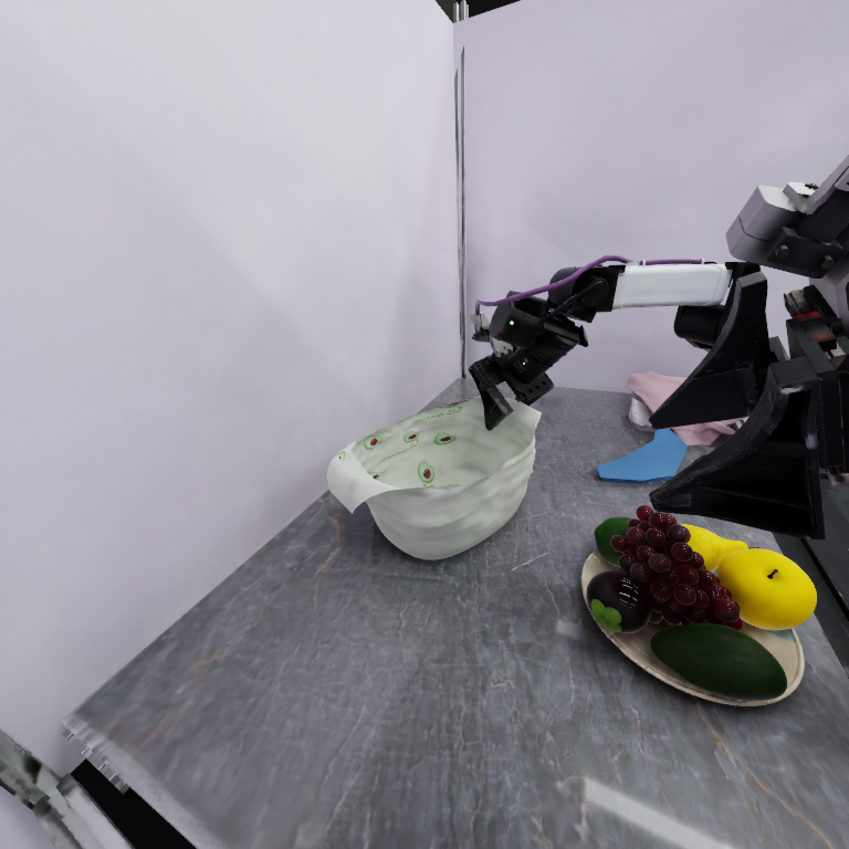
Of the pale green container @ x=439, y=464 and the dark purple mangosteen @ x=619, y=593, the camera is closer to the dark purple mangosteen.
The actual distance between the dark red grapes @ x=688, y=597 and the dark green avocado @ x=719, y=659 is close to five centimetres.
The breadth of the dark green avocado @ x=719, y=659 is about six centimetres.
